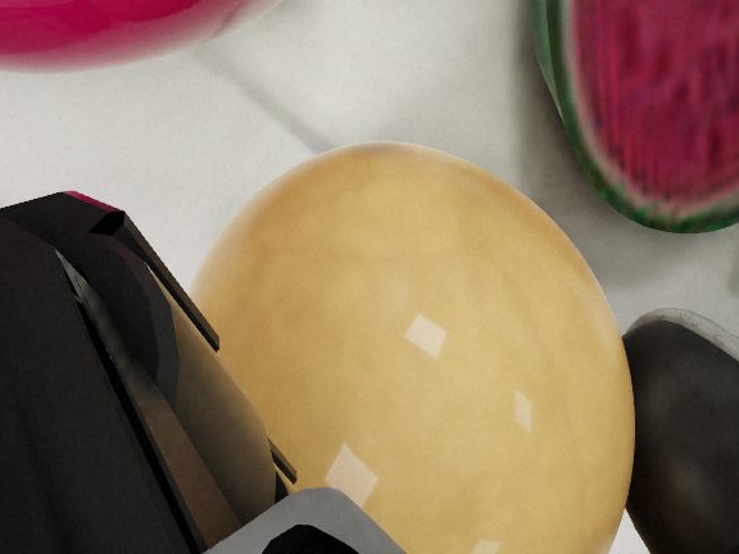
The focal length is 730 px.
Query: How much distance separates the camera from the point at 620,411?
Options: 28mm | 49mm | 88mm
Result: 88mm
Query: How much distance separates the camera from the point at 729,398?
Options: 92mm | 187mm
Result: 92mm
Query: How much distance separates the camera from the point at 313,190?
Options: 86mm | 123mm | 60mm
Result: 86mm
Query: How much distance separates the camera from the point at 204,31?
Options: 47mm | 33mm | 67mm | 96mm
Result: 96mm
